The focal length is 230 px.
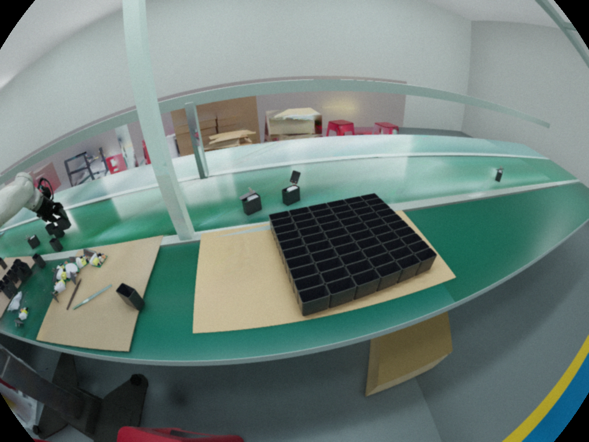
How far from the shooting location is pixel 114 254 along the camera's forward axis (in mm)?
583

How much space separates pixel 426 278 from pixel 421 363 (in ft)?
1.826

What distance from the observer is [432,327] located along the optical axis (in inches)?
33.99

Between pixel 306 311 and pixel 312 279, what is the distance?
0.220 ft

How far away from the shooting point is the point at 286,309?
17.71 inches

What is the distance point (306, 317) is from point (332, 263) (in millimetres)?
131

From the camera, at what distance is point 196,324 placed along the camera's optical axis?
1.372ft

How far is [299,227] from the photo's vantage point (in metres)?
0.603

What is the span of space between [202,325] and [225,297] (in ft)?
0.271

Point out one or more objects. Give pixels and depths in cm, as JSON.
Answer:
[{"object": "filled housing", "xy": [254, 204], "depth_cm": 71.8}]

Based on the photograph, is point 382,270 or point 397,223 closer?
point 382,270

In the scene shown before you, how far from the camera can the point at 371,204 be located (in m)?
0.674

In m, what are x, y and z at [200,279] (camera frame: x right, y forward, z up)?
(-0.223, 0.516, -0.139)

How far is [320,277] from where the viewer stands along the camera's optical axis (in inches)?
17.73

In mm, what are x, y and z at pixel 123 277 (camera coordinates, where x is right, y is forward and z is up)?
(-464, 510, -153)

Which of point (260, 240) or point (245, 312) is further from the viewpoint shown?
point (260, 240)

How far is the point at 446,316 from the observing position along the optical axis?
0.896 m

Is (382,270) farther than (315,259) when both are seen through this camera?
No
